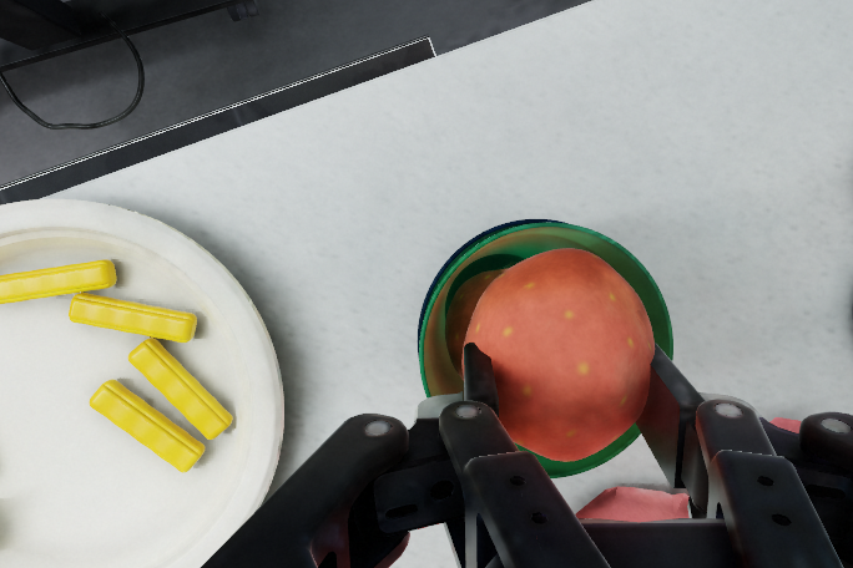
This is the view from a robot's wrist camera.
From the fingertips, how far forward (along the gripper axis) is the toy fry located at (122, 410)? Use a full sentence.

The forward distance from the fingertips along the gripper's pointing direction to the toy fry located at (122, 410) is 70 mm.

Gripper needs to face the toy fry located at (122, 410). What's the shift across and up/down? Use a full sentence.

The sideways and vertical offset from the gripper's axis to the toy fry located at (122, 410) is 171 mm left and 53 mm down.

